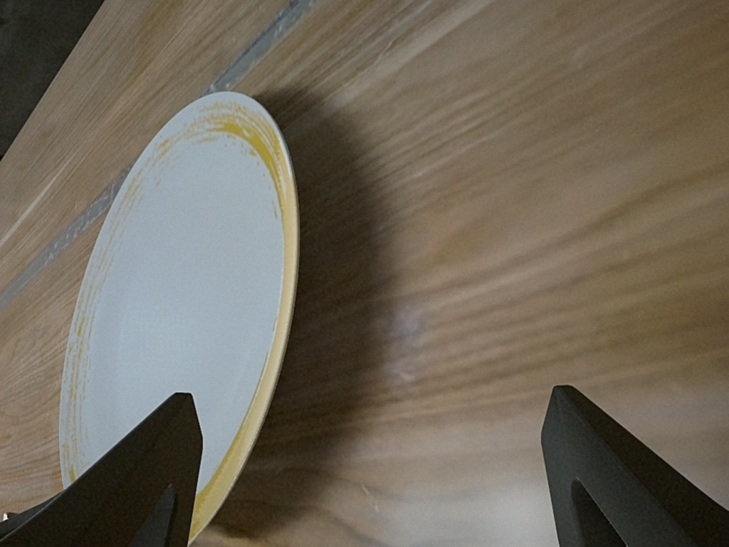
Pixel (119, 12) and pixel (338, 482): which is further from the camera?
Answer: Pixel (119, 12)
Camera distance of pixel (272, 476) in m?
Answer: 0.285 m
Which is farther out, pixel (458, 272) or pixel (273, 537)?
Answer: Pixel (273, 537)
